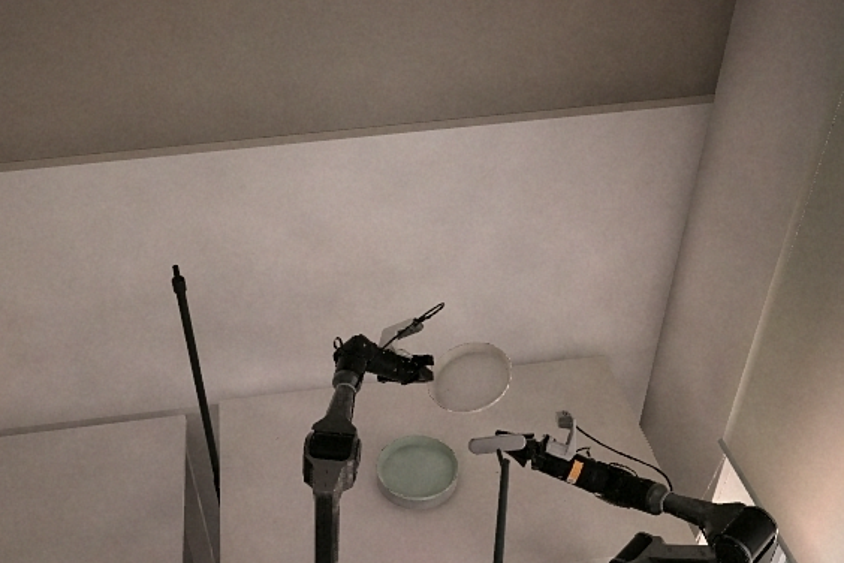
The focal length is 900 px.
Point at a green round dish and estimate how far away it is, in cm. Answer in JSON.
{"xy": [418, 464], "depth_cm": 204.7}
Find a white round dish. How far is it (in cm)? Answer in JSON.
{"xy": [476, 366], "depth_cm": 194.5}
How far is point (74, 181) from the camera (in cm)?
182.9
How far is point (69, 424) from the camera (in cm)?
225.6
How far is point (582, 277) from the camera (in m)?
2.17
